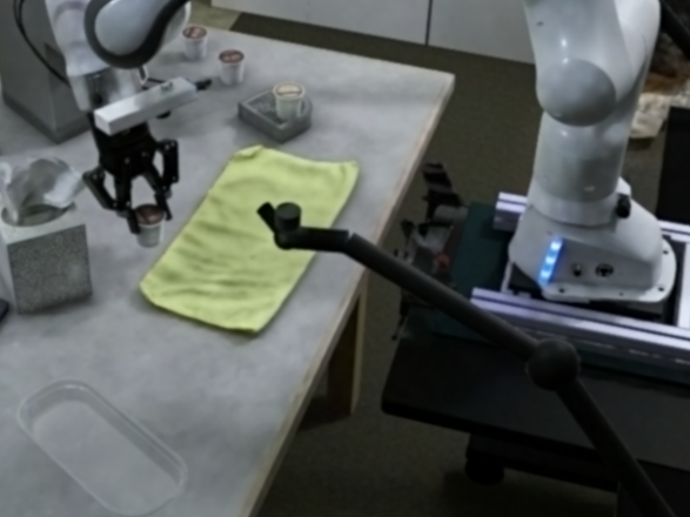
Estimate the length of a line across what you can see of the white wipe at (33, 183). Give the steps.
True size ≈ 10.7 cm
Opposite edges: (1, 194), (76, 170)
Apparent size = √((76 − 1)² + (194 − 170)²) = 79 px
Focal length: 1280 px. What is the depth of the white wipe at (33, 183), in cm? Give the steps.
Depth = focal length × true size / apparent size = 1280 × 10.7 / 79 = 173.4 cm
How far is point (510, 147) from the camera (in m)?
3.317
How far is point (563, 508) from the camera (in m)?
2.459
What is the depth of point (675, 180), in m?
2.013
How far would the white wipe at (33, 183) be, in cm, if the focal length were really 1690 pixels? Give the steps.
Depth = focal length × true size / apparent size = 1690 × 10.7 / 79 = 228.9 cm
